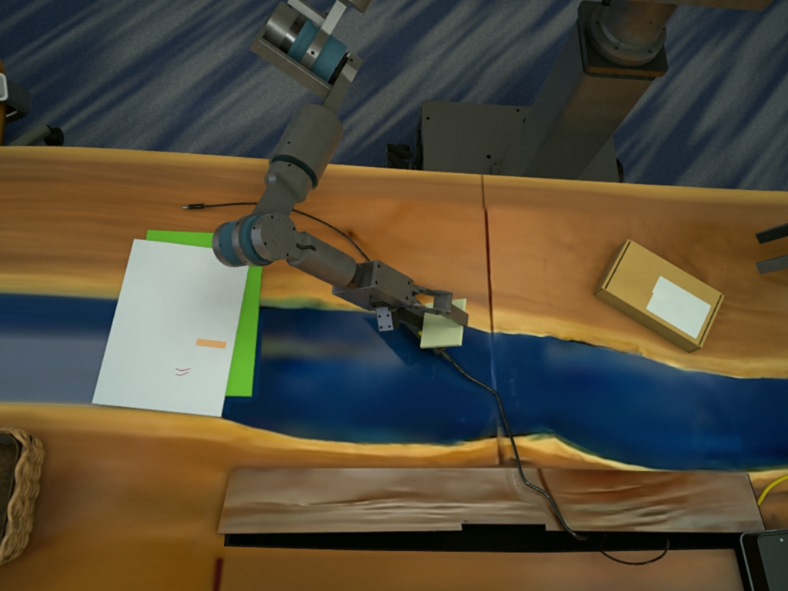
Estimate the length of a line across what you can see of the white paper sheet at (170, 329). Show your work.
Real size: about 29.7 cm
Edges: (156, 410), (187, 244)
Apparent size = sqrt((187 - 156)^2 + (410 - 244)^2) = 169 px
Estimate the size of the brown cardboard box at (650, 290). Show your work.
Real size: about 21.5 cm
Edges: (607, 265), (710, 326)
Apparent size = sqrt((710 - 607)^2 + (326 - 265)^2) = 120 px
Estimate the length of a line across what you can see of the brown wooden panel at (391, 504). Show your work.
Real size: about 9.9 cm
Edges: (391, 467), (392, 531)
Apparent size = sqrt((392 - 391)^2 + (531 - 467)^2) = 64 px
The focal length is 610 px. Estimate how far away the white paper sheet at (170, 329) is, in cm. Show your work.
Distance from the camera = focal length * real size / apparent size = 610 * 29.7 / 169 = 107.2 cm
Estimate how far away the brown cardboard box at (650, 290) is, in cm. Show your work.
Distance from the camera = focal length * real size / apparent size = 610 * 21.5 / 120 = 109.3 cm
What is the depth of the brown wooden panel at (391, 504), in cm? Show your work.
Distance from the camera = focal length * real size / apparent size = 610 * 9.9 / 64 = 94.4 cm
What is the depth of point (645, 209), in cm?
122.8
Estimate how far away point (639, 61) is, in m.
1.063
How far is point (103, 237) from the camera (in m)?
1.094
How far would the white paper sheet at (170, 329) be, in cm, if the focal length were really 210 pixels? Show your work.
Distance from the camera = focal length * real size / apparent size = 210 * 29.7 / 169 = 36.9 cm
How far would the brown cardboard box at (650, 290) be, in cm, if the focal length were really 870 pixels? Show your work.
Distance from the camera = focal length * real size / apparent size = 870 * 21.5 / 120 = 155.9 cm
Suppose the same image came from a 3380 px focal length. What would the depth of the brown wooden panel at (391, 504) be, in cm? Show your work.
Distance from the camera = focal length * real size / apparent size = 3380 * 9.9 / 64 = 522.8 cm
